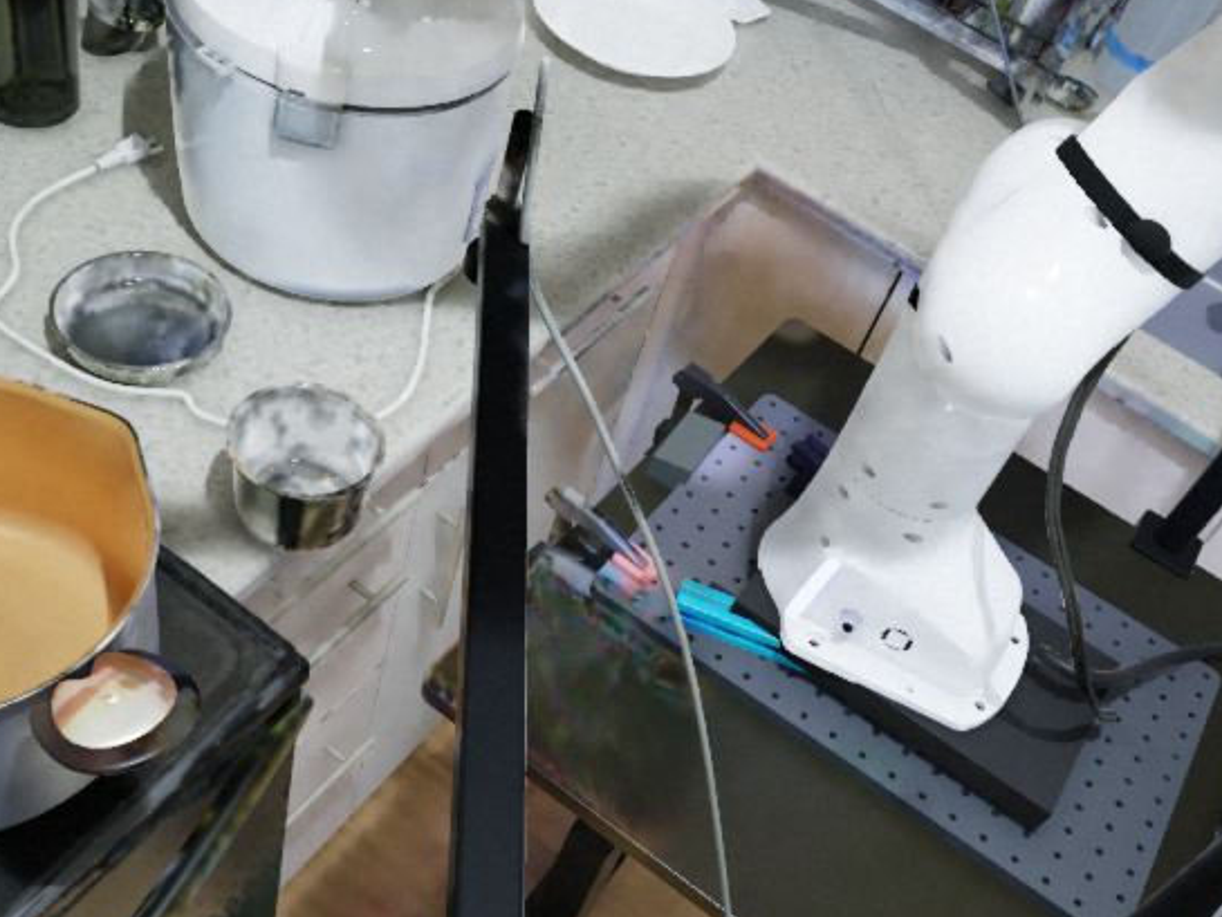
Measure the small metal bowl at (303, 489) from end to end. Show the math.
True size ≈ 12.0 cm
Edges: (304, 381), (304, 551)
Size in the image = 551 - 381 = 170 px
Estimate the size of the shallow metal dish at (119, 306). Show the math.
True size ≈ 13.2 cm
Edges: (49, 317), (232, 317)
Size in the image = 232 - 49 = 183 px
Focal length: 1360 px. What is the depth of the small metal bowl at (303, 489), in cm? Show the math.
Distance from the camera = focal length * true size / size in the image = 1360 * 12.0 / 170 = 96.0 cm
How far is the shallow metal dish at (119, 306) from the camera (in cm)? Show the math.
Distance from the camera = focal length * true size / size in the image = 1360 * 13.2 / 183 = 98.1 cm
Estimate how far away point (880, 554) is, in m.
0.976
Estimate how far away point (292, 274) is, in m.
1.104
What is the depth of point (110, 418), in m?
0.778
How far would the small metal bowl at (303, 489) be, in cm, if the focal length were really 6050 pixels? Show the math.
Distance from the camera = focal length * true size / size in the image = 6050 * 12.0 / 170 = 427.1 cm
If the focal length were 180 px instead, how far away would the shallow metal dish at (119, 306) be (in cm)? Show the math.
Distance from the camera = focal length * true size / size in the image = 180 * 13.2 / 183 = 13.0 cm
